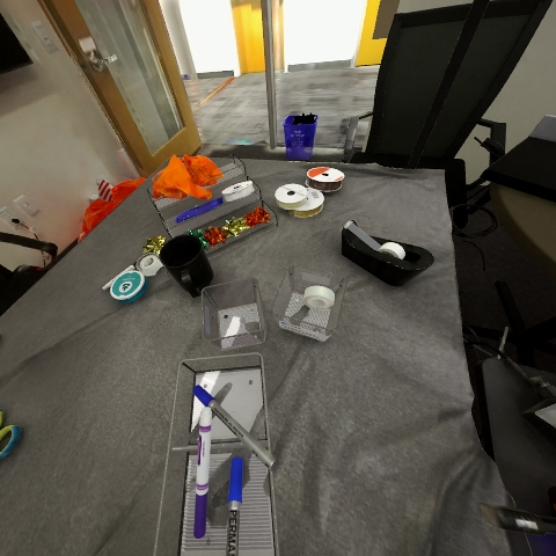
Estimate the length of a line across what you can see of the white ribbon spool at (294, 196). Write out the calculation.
Actual size ≈ 7.8 cm
Opposite edges: (275, 196), (306, 196)
Apparent size = 306 − 275 = 31 px
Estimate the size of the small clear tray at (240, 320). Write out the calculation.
Actual size ≈ 11.2 cm
Opposite edges: (224, 282), (237, 347)
Apparent size = √((237 − 224)² + (347 − 282)²) = 66 px
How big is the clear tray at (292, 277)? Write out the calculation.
Actual size ≈ 10.2 cm
Opposite edges: (275, 295), (341, 310)
Apparent size = √((341 − 275)² + (310 − 295)²) = 68 px
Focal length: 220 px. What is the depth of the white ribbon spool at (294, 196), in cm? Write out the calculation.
Depth = focal length × actual size ÷ apparent size = 220 × 7.8 ÷ 31 = 55.4 cm
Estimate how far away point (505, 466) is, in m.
0.264
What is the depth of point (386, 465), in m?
0.281
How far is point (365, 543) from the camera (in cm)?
24.7
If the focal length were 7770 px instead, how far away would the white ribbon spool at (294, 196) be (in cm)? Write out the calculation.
Depth = focal length × actual size ÷ apparent size = 7770 × 7.8 ÷ 31 = 1955.0 cm
